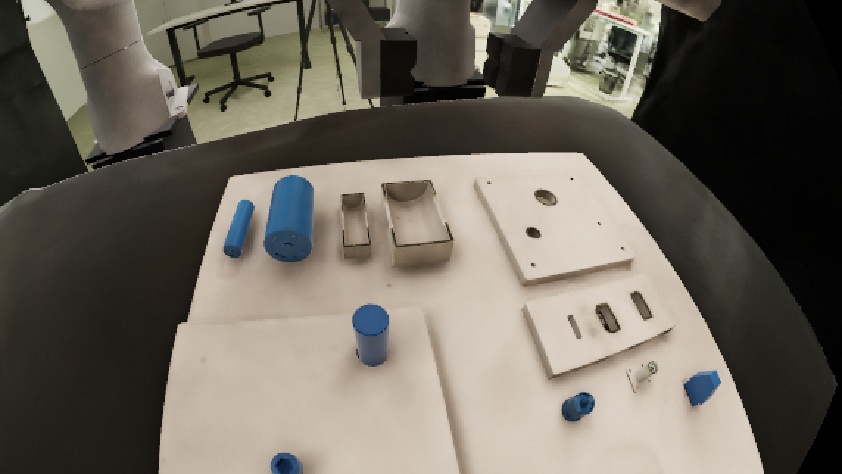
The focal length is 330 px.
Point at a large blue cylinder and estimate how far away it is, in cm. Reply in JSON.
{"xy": [284, 199], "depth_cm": 21.6}
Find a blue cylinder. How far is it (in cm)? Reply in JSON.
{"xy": [376, 343], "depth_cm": 13.8}
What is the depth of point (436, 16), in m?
0.389
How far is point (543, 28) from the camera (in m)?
0.075
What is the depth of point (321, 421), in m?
0.135
